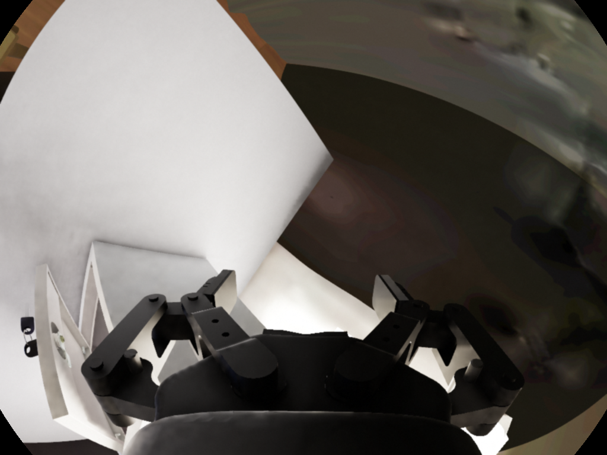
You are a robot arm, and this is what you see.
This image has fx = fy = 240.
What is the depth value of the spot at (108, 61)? 0.165m
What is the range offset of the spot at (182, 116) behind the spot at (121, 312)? 0.078m
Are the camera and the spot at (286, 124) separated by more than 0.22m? yes
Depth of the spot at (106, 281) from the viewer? 0.219m
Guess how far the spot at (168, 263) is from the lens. 0.348m
